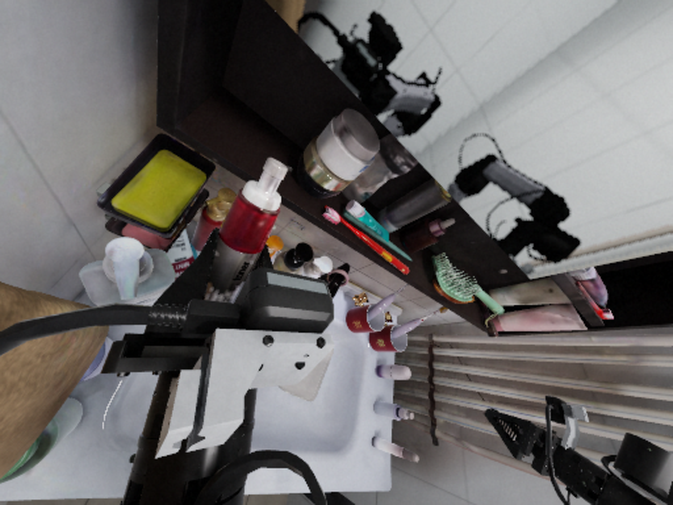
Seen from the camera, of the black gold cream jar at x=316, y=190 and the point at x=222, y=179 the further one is the point at x=222, y=179.
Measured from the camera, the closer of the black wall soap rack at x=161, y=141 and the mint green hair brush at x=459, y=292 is the black wall soap rack.
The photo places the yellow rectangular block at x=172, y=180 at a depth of 31 cm.
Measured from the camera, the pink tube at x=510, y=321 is 50 cm away.
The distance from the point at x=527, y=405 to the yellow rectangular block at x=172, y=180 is 97 cm.
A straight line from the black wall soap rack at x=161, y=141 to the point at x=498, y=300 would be 73 cm long.
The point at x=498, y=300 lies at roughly 52 cm from the camera.
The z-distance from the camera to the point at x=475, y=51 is 14 cm.
